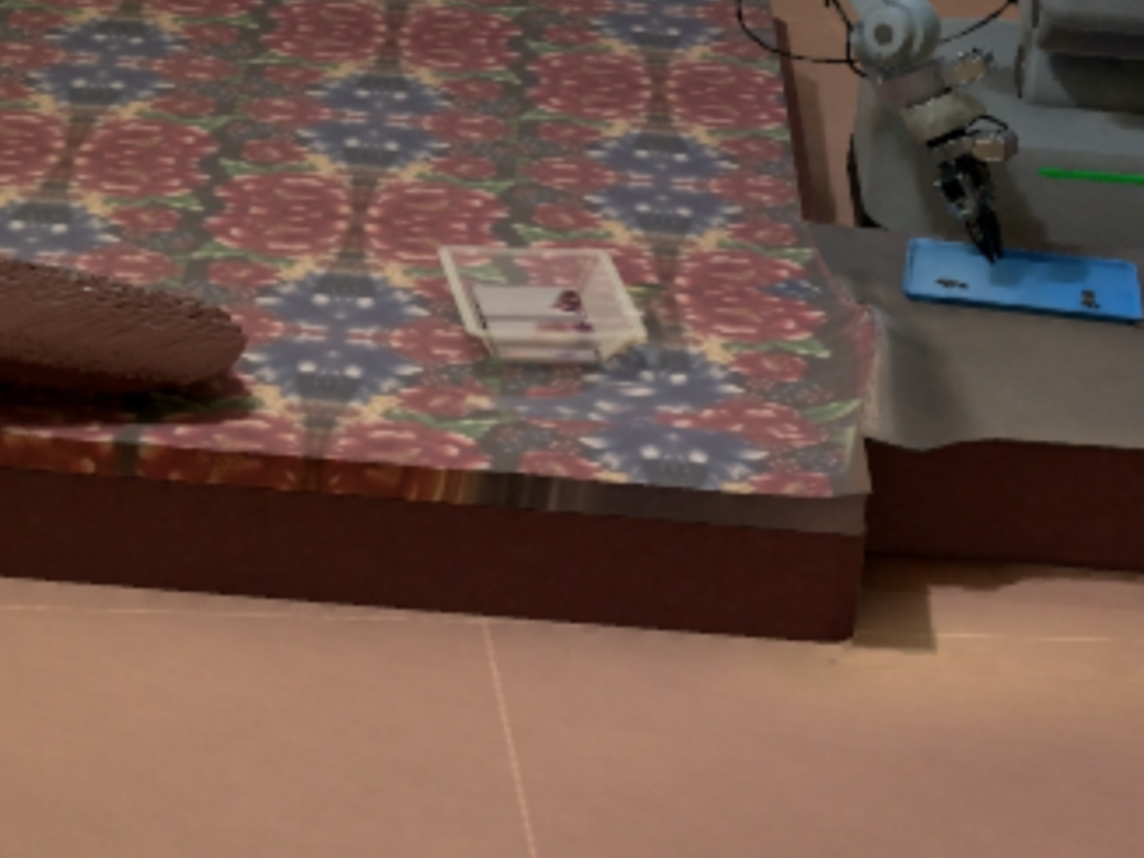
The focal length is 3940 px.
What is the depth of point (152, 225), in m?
4.78
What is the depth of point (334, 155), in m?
5.09
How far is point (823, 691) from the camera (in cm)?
407.0
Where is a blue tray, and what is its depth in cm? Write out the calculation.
Position in the image: (998, 281)
Endpoints: (906, 268), (1140, 294)
Span in the image = sqrt((1140 - 906)**2 + (294 - 268)**2) = 235 px
True span ~ 28.5 cm
Depth = focal length * true span / span in the image = 3940 * 28.5 / 235 = 477.8 cm
